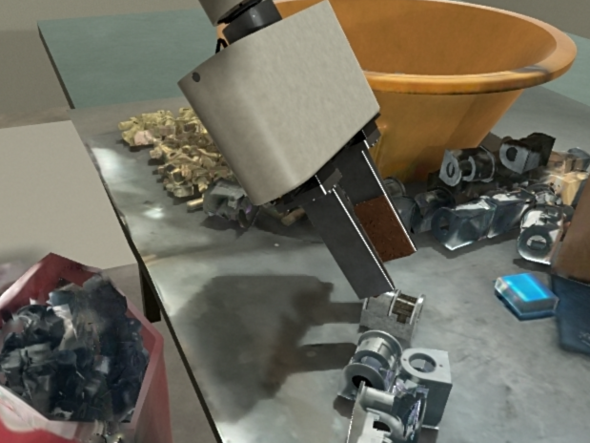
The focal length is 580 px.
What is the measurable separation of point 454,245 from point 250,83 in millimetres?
270

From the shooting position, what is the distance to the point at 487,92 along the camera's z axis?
50.9 centimetres

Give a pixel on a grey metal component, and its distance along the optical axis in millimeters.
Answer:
(227, 192), 522 millimeters

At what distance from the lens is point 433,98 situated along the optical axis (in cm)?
52.8

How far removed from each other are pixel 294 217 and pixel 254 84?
0.229 meters

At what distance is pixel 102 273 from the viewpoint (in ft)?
2.442

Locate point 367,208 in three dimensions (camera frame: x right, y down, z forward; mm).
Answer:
(50, -8, 424)

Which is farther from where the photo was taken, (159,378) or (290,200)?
(159,378)

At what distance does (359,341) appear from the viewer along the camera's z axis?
1.255ft

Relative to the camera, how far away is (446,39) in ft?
2.498

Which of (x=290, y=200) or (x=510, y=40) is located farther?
(x=510, y=40)

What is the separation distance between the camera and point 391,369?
1.197 ft

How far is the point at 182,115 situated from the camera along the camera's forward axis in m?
0.723

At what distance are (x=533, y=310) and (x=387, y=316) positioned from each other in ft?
0.374

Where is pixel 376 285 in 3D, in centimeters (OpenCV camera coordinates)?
(5.2, 4.3, 38.8)

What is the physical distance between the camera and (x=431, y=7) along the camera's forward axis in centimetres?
77.0

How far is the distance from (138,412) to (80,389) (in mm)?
84
